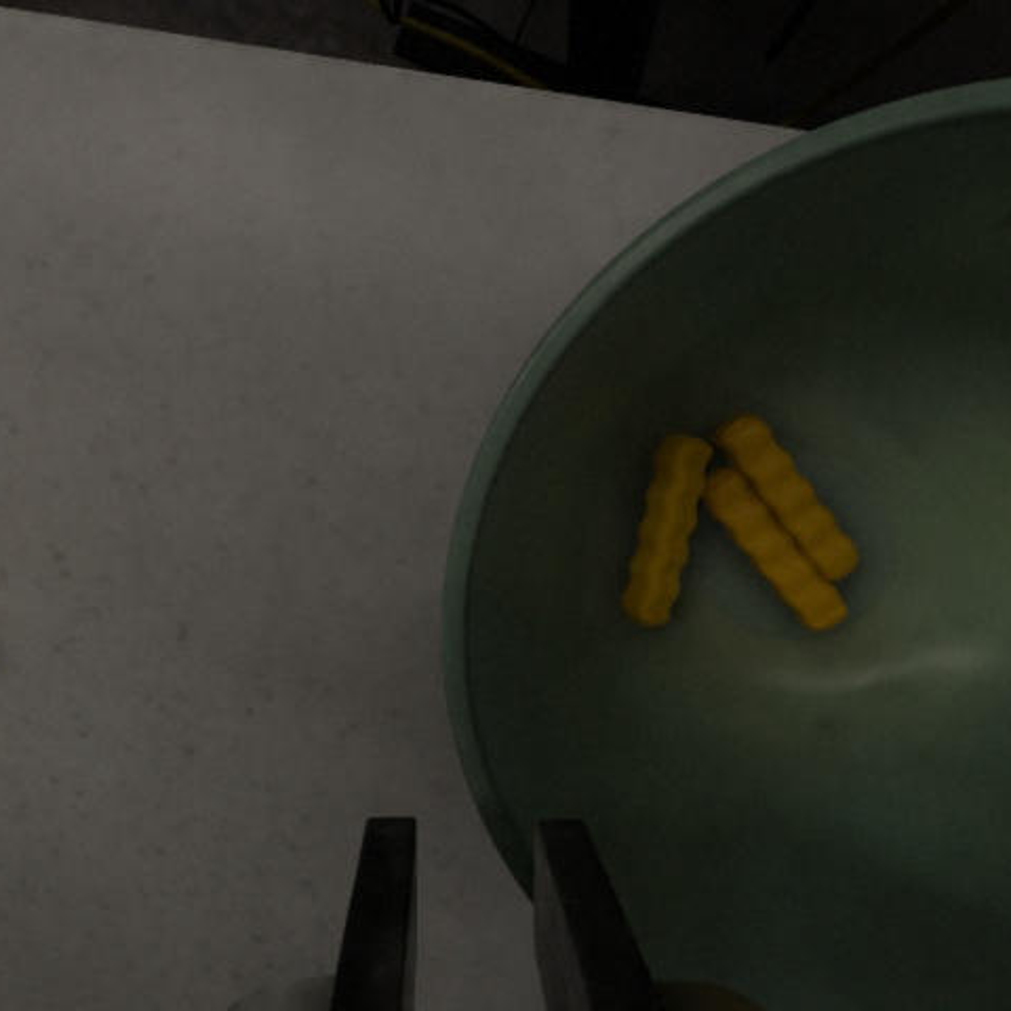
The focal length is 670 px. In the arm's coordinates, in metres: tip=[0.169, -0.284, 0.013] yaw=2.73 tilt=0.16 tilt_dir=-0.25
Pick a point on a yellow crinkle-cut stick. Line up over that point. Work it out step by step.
Yellow crinkle-cut stick: pixel (647, 578)
Where the gripper would land: (489, 797)
Offset right in the picture ≈ 0.034 m
Offset up in the picture ≈ 0.025 m
Picture right, in the arm's axes = (cos(yaw), sin(yaw)) = (cos(2.73), sin(2.73)) = (-0.916, 0.400)
Picture up, in the arm's axes = (-sin(yaw), cos(yaw)) = (-0.400, -0.916)
Move = offset right × picture right + offset up × picture up = 0.034 × (-0.916, 0.400) + 0.025 × (-0.400, -0.916) = (-0.041, -0.009) m
Target = tip + move = (0.169, -0.284) + (-0.041, -0.009) = (0.128, -0.293) m
Distance to move = √((-0.041)² + (-0.009)²) = 0.042 m
Lined up already (within 0.02 m)? 0.042 ≥ 0.02, so no
